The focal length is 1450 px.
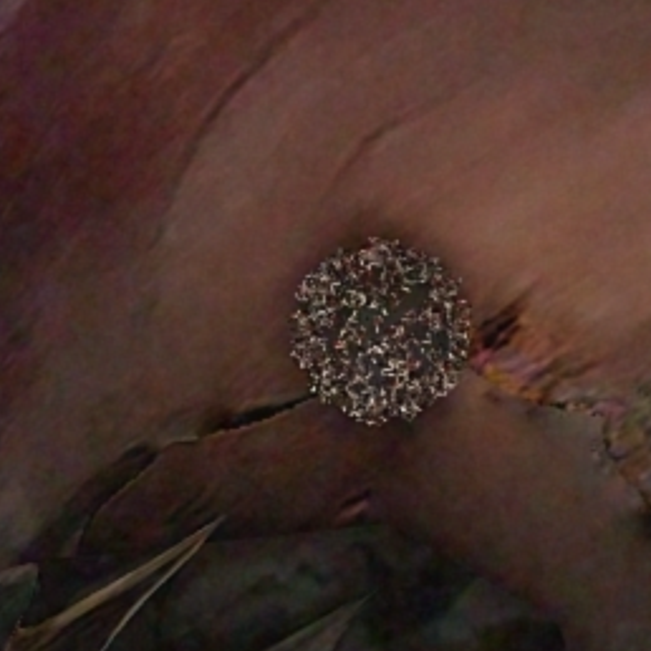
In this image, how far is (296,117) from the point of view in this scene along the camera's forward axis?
0.47 meters

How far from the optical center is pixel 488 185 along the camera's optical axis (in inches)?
18.26

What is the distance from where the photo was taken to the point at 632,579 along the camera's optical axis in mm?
447

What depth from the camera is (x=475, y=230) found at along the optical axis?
0.46 m

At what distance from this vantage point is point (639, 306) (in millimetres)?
455

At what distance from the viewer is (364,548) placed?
17.23 inches

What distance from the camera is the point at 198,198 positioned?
1.547 feet

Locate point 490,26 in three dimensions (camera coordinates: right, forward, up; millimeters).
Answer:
(55, 471, 99)

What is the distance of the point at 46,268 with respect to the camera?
47.4 cm

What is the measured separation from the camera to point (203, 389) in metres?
0.46
